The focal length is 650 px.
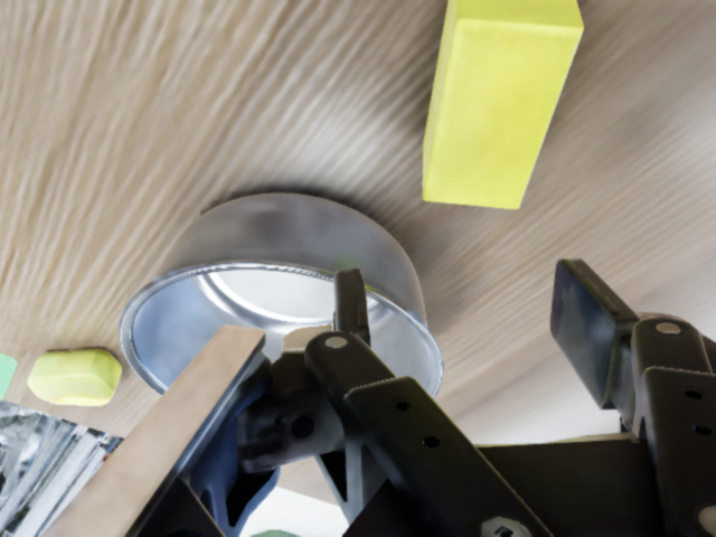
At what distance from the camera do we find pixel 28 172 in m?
0.24

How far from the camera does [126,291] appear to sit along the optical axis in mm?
292

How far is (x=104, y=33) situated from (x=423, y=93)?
98 millimetres

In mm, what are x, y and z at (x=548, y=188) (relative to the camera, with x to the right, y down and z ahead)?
(66, -28, 228)

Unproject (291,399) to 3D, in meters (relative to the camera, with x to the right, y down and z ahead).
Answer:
(-0.012, 0.024, 0.120)

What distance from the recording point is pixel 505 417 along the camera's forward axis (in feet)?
1.17

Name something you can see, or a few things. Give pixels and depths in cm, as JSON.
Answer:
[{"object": "yellow block", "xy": [488, 92], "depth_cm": 16.5}]

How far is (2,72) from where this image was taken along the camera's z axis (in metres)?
0.20

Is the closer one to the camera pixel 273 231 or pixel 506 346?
pixel 273 231

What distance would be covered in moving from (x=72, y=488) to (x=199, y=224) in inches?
39.47

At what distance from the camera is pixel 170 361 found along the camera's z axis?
0.26 meters

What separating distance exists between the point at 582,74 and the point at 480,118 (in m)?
0.04

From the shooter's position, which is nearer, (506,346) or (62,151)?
(62,151)

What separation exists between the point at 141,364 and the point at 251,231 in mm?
77

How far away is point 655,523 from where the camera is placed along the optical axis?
0.08m

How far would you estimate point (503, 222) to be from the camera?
9.52 inches

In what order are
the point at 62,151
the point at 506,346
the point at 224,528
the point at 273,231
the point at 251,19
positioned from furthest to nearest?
the point at 506,346 > the point at 62,151 > the point at 273,231 > the point at 251,19 > the point at 224,528

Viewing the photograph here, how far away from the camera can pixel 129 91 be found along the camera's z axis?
0.682 ft
